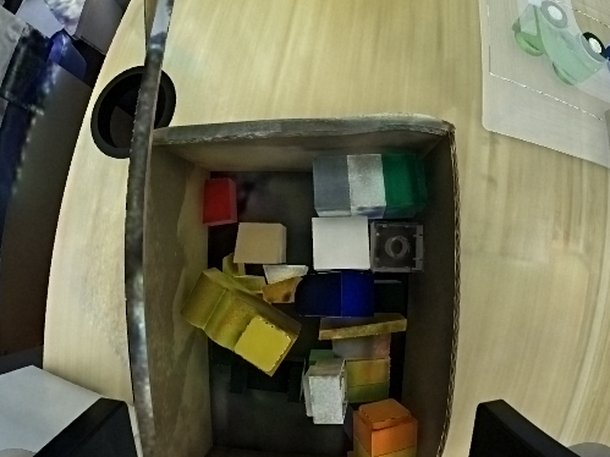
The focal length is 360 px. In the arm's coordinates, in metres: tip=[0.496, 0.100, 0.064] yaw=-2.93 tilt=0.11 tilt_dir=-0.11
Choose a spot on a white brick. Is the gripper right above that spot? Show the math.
White brick: at (322, 380)
Spot straight below the gripper: (320, 327)
Error right in the image ~ 0.003 m
Error up in the image ~ -0.025 m
Image right, in the arm's axes = (cos(yaw), sin(yaw)) = (cos(-2.93), sin(-2.93)) = (-0.978, -0.210)
Image up, in the arm's axes = (-sin(yaw), cos(yaw)) = (0.210, -0.978)
Move = error right * image right + error up * image up = 0.003 * (-0.978, -0.210) + (-0.025) * (0.210, -0.978) = (-0.008, 0.024) m
Target = tip + move = (0.496, 0.100) + (-0.008, 0.024) = (0.488, 0.124) m
Distance to move = sqrt((-0.008)**2 + 0.024**2) = 0.025 m
Lined up (within 0.02 m)? 0.025 >= 0.02, so no
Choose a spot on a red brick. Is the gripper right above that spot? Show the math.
Red brick: at (223, 191)
Spot straight below the gripper: (320, 327)
Error right in the image ~ -0.070 m
Error up in the image ~ 0.094 m
Image right, in the arm's axes = (cos(yaw), sin(yaw)) = (cos(-2.93), sin(-2.93)) = (-0.978, -0.210)
Image up, in the arm's axes = (-sin(yaw), cos(yaw)) = (0.210, -0.978)
Move = error right * image right + error up * image up = -0.070 * (-0.978, -0.210) + 0.094 * (0.210, -0.978) = (0.088, -0.077) m
Target = tip + move = (0.496, 0.100) + (0.088, -0.077) = (0.584, 0.023) m
Distance to move = sqrt(0.088**2 + (-0.077)**2) = 0.117 m
Lined up (within 0.02 m)? 0.117 >= 0.02, so no
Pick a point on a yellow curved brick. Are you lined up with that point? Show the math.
Yellow curved brick: at (268, 343)
Spot straight below the gripper: (320, 327)
Error right in the image ~ -0.028 m
Error up in the image ~ -0.004 m
Image right, in the arm's axes = (cos(yaw), sin(yaw)) = (cos(-2.93), sin(-2.93)) = (-0.978, -0.210)
Image up, in the arm's axes = (-sin(yaw), cos(yaw)) = (0.210, -0.978)
Move = error right * image right + error up * image up = -0.028 * (-0.978, -0.210) + (-0.004) * (0.210, -0.978) = (0.027, 0.010) m
Target = tip + move = (0.496, 0.100) + (0.027, 0.010) = (0.523, 0.110) m
Distance to move = sqrt(0.027**2 + 0.010**2) = 0.029 m
Lined up (within 0.02 m)? 0.029 >= 0.02, so no
